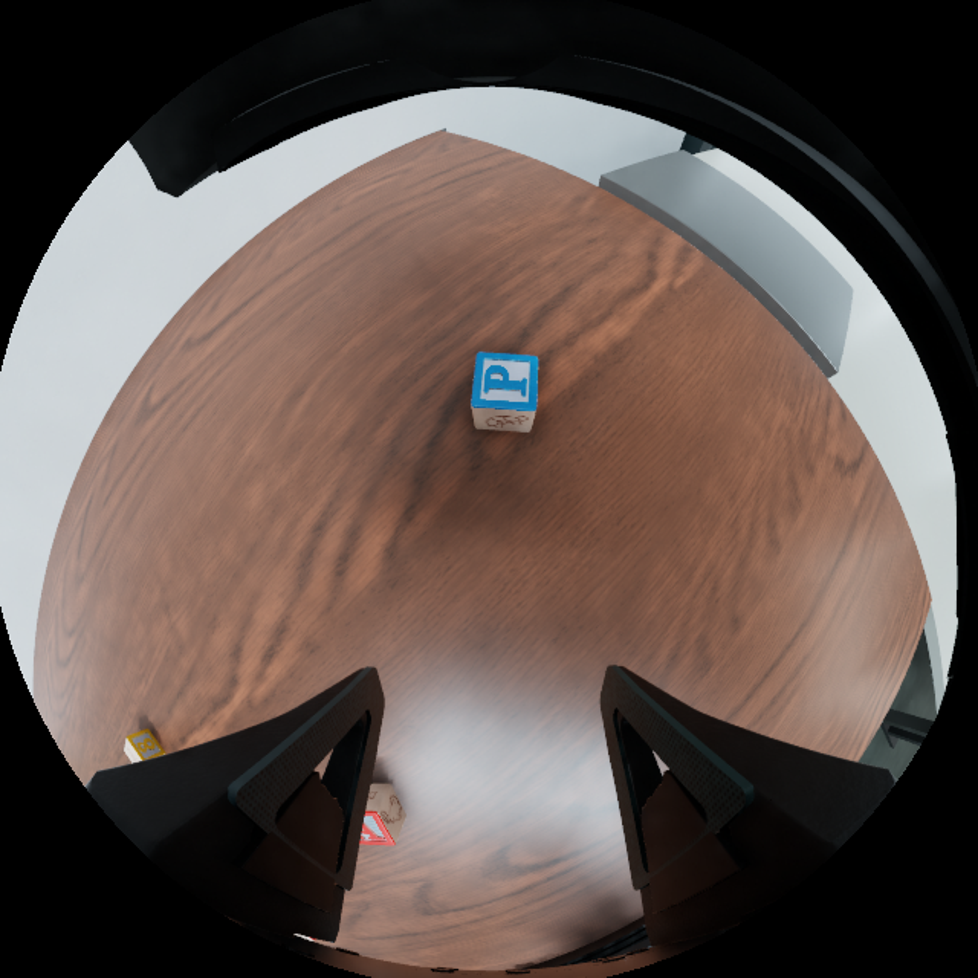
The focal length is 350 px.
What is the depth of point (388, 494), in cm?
18.0
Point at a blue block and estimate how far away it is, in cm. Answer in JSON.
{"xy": [500, 373], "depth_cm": 15.8}
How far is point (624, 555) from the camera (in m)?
0.171
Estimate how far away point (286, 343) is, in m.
0.202
